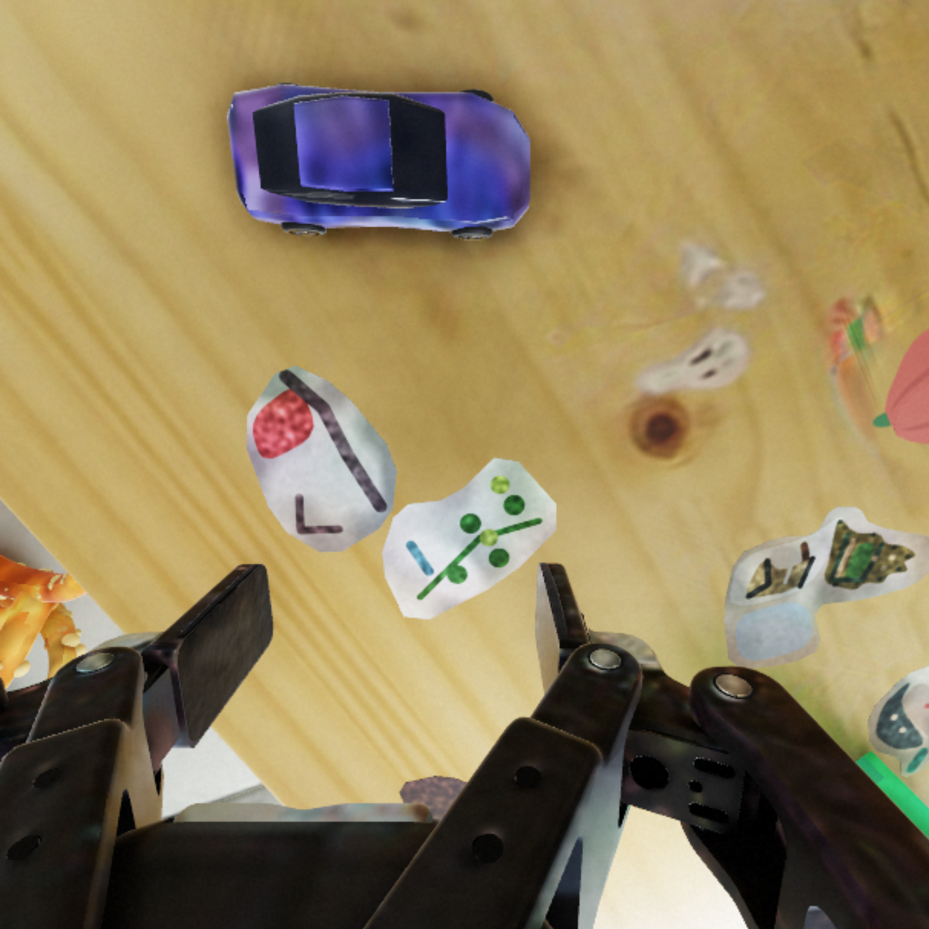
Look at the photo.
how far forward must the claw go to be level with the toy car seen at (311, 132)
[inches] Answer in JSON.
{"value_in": 0.4}
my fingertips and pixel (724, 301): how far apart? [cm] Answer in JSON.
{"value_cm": 12.5}
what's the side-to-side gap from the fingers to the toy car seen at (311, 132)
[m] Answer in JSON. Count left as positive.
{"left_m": 0.020}
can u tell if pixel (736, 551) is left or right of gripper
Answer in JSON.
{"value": "right"}
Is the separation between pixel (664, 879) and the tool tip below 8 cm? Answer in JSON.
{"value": false}
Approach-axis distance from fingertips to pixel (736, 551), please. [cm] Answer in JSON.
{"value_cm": 3.6}
